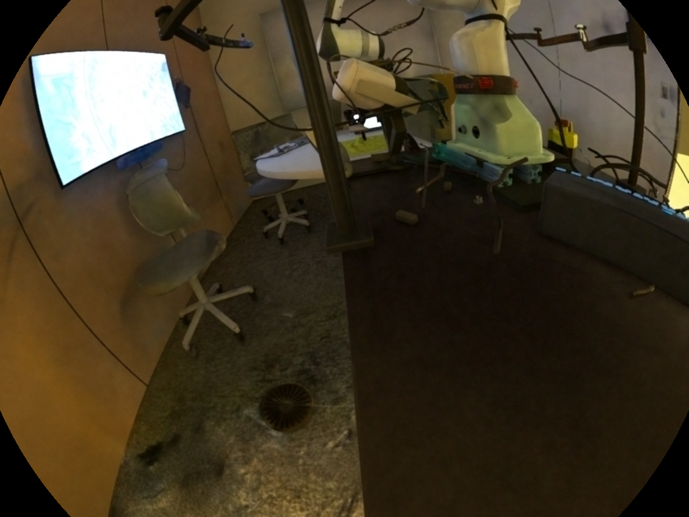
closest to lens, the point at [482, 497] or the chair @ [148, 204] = the point at [482, 497]
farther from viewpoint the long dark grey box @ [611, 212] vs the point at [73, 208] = the point at [73, 208]
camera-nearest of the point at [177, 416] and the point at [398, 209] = the point at [398, 209]
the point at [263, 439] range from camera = 0.78 m
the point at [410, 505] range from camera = 0.09 m
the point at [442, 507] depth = 0.08 m
